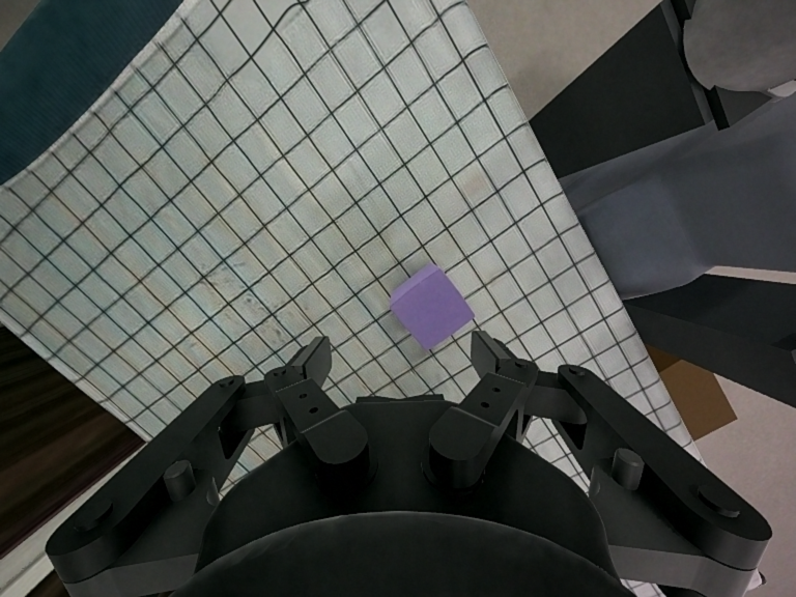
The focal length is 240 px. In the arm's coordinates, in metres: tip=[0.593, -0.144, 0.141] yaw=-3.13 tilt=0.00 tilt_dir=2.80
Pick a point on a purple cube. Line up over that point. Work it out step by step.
Purple cube: pixel (429, 302)
Where the gripper would land: (399, 299)
Offset right in the image ≈ 0.033 m
Offset up in the image ≈ -0.003 m
Image right, in the arm's axes = (cos(yaw), sin(yaw)) = (cos(-3.13), sin(-3.13)) = (-1.000, -0.012)
Image up, in the arm's axes = (-sin(yaw), cos(yaw)) = (0.012, -1.000)
Move = offset right × image right + offset up × image up = 0.033 × (-1.000, -0.012) + (-0.003) × (0.012, -1.000) = (-0.033, 0.003) m
Target = tip + move = (0.593, -0.144) + (-0.033, 0.003) = (0.560, -0.141) m
Distance to move = √((-0.033)² + 0.003²) = 0.033 m
Lined up before the move (within 0.02 m)? 0.033 ≥ 0.02, so no
